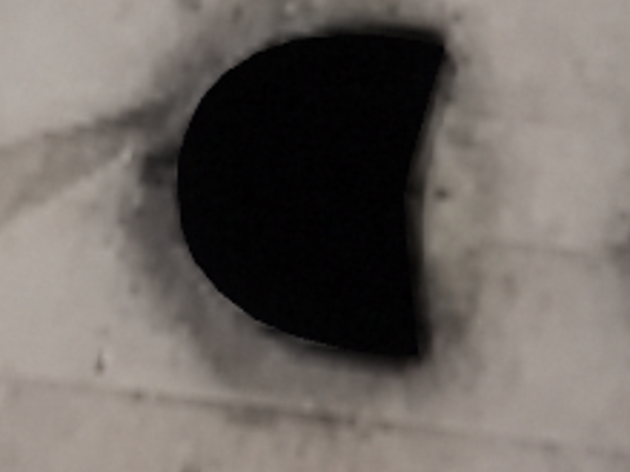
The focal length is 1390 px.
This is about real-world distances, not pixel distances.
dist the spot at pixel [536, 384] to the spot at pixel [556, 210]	0.028 meters
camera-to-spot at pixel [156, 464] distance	0.211 meters
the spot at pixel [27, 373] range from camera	0.214 meters
